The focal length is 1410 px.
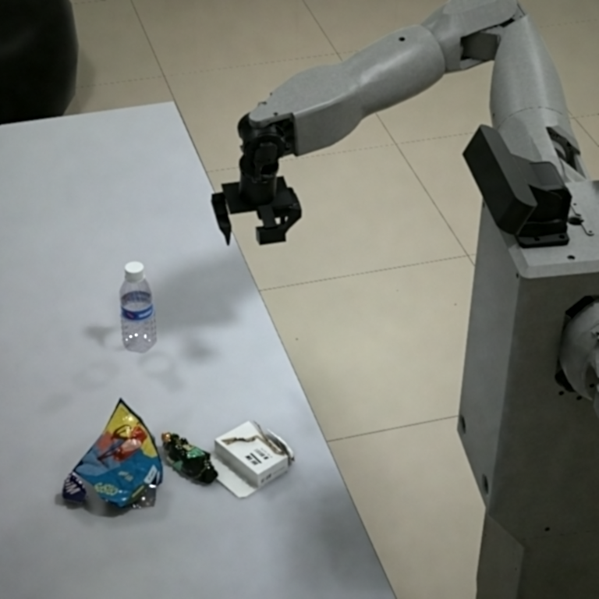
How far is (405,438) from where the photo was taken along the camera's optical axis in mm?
3331

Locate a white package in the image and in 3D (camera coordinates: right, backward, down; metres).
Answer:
(235, 462), at (-0.099, -2.165, 0.250)

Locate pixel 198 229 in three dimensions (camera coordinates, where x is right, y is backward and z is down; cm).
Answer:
(-19.1, -267.8, -13.2)

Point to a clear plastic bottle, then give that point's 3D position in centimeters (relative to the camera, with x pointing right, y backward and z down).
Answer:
(135, 313), at (-27.1, -233.2, 2.3)

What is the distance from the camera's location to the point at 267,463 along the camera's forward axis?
2144 mm

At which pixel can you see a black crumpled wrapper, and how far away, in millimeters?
(177,447), 2162 millimeters

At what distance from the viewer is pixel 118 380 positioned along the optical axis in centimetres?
233.8

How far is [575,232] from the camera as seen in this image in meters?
1.726

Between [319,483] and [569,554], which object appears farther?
[319,483]

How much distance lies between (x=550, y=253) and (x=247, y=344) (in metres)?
0.832

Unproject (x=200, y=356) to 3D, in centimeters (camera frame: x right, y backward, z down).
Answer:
(-16.7, -238.9, 9.6)

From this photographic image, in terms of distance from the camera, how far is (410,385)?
347.8cm

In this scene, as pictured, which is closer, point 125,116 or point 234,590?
point 234,590

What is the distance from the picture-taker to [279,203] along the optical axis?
2.217m

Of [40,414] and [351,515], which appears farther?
[40,414]

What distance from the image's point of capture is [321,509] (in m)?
2.114

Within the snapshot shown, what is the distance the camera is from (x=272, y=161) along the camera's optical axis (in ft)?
6.989

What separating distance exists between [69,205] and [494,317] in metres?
1.180

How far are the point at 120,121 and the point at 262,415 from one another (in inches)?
37.81

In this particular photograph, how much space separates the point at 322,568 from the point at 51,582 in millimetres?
384
